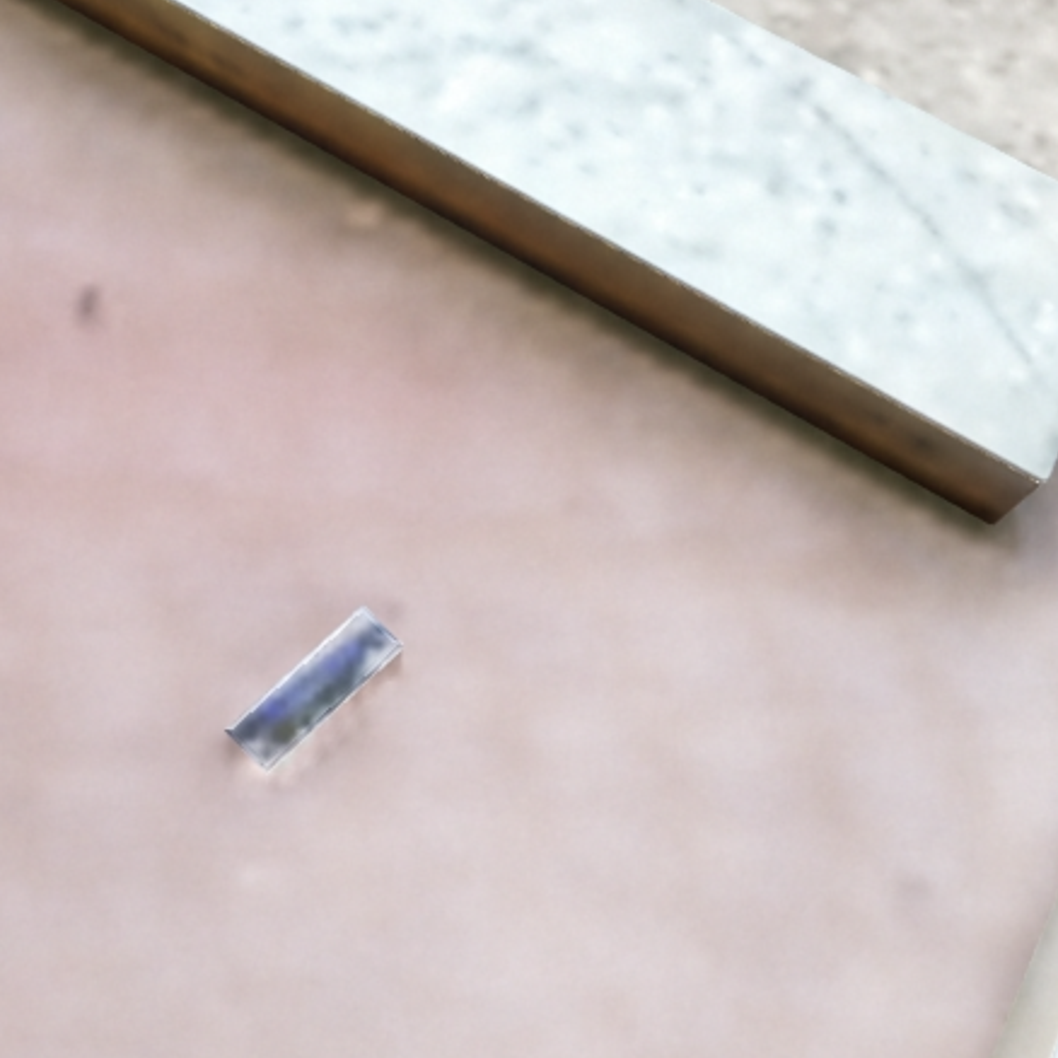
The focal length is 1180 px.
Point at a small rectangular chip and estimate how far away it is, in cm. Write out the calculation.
Location: (336, 653)
Edges: (245, 753), (381, 625)
Size in pixels = sqrt((381 - 245)^2 + (753 - 625)^2) = 187 px
Real size: about 2.1 cm
Distance from the camera = focal length * real size / size in pixels = 1180 * 2.1 / 187 = 13.3 cm
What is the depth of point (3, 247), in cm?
15.4
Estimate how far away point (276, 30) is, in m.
0.152
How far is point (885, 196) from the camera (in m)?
0.150
